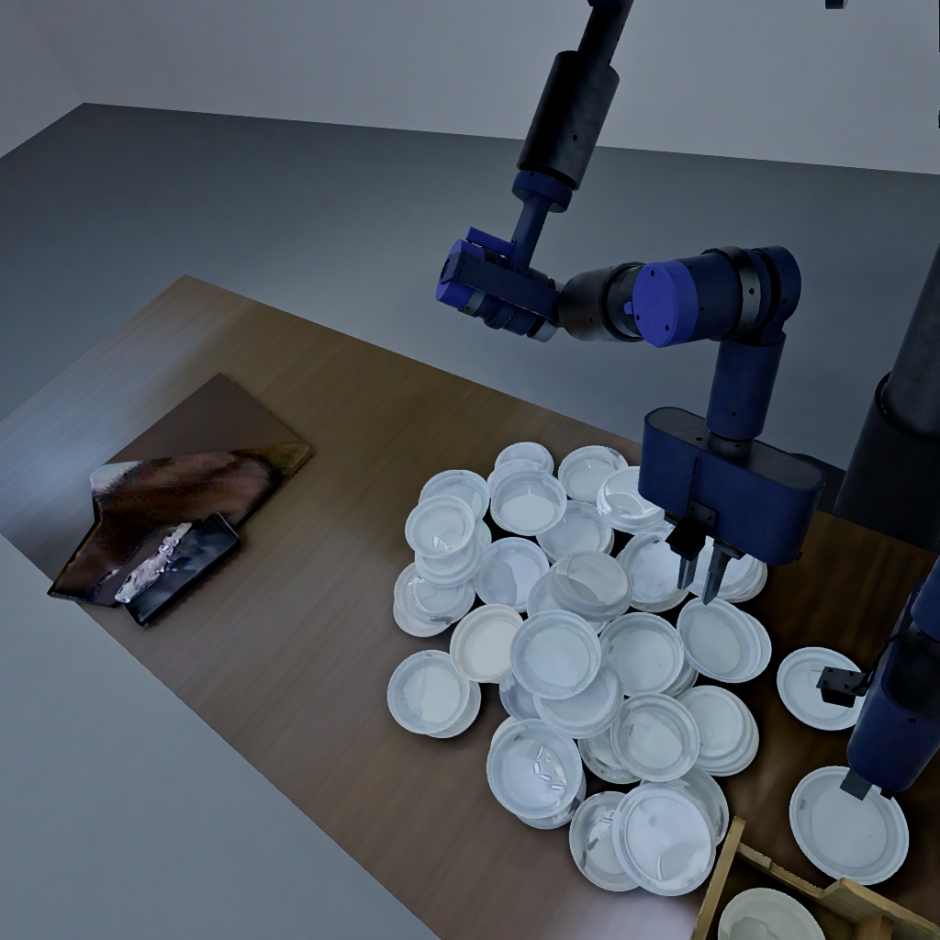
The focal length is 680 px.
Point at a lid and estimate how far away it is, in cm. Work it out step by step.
Location: (487, 641)
Opposite edges: (475, 682), (493, 604)
Size in the image = √((493 − 475)² + (682 − 604)²) = 80 px
Actual size ≈ 8.8 cm
Distance = focal length × actual size / size in the image = 680 × 8.8 / 80 = 74.8 cm
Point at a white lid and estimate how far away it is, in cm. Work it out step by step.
Location: (653, 852)
Opposite edges: (628, 874), (699, 803)
Size in the image = √((699 − 628)² + (874 − 803)²) = 100 px
Actual size ≈ 8.8 cm
Distance = focal length × actual size / size in the image = 680 × 8.8 / 100 = 59.8 cm
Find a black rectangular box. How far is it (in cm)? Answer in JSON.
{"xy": [188, 565], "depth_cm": 92.5}
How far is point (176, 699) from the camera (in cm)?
201.4
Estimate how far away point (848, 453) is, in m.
2.027
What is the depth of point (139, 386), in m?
1.234
